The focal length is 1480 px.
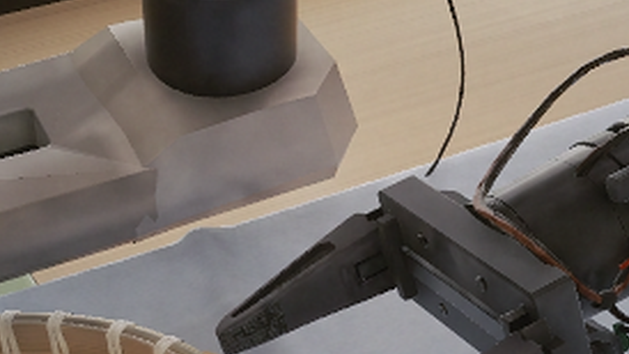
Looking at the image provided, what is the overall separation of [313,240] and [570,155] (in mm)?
255

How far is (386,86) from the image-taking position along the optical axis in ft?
7.57

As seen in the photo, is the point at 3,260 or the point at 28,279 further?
the point at 28,279

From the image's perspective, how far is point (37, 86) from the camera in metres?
0.84

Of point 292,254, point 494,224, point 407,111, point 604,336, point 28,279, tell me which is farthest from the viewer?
point 407,111

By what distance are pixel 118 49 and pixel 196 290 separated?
175mm

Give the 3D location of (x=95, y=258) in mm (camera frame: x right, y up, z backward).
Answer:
(-272, -101, -1861)

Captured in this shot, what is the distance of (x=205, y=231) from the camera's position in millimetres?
770

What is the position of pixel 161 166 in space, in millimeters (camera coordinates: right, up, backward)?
(-80, 5, -788)

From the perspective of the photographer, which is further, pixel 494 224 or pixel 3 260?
pixel 3 260

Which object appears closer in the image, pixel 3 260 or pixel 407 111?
pixel 3 260

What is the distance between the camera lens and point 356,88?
7.590ft

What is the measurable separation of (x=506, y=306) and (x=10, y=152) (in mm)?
427

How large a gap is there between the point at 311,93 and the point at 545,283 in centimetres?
36.5

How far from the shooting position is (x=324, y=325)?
681mm

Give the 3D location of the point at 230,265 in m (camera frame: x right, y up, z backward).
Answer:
(-0.041, -0.044, -0.737)

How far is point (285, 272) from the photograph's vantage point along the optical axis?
54.8 centimetres

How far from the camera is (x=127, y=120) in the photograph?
809 millimetres

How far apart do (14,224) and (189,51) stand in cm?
12.7

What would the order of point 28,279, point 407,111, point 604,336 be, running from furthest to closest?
1. point 407,111
2. point 28,279
3. point 604,336

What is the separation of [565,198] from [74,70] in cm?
41.0

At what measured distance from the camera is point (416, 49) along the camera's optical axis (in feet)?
8.04

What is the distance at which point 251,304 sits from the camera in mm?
542
